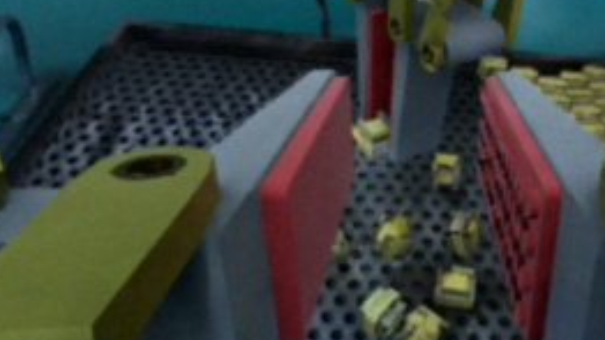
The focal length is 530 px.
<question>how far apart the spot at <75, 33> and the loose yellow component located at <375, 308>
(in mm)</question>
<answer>around 298 mm</answer>
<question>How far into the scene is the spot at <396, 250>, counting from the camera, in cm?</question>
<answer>around 24.7 cm</answer>
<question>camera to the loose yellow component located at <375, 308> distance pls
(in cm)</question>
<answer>around 21.9 cm</answer>
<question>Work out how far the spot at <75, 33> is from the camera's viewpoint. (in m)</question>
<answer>around 0.408 m</answer>
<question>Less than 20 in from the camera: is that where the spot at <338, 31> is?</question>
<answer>yes</answer>
